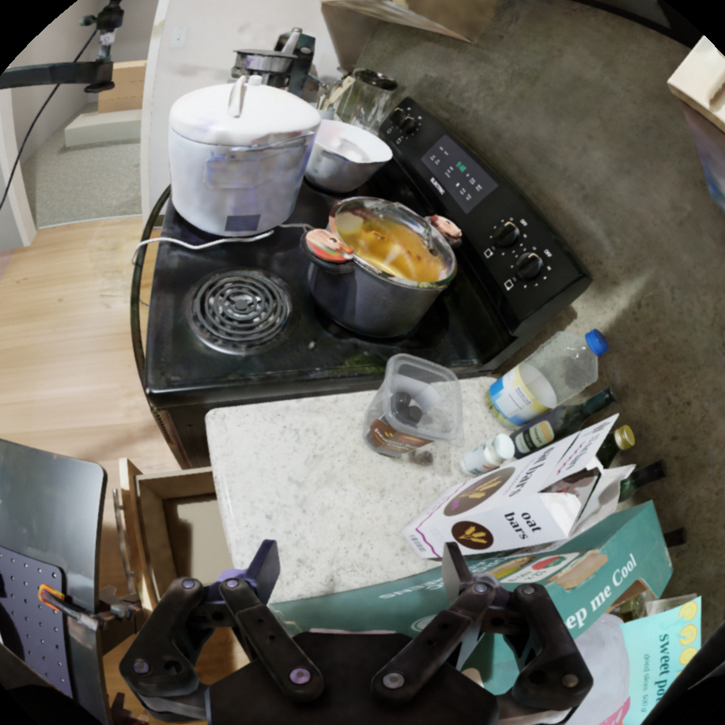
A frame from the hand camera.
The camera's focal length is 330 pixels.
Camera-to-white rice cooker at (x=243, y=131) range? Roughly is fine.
36cm
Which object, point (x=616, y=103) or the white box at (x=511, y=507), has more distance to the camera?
point (x=616, y=103)
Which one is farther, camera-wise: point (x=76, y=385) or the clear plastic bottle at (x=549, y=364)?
point (x=76, y=385)
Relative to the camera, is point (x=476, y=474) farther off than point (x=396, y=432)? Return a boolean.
true
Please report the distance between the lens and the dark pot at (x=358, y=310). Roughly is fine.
49cm
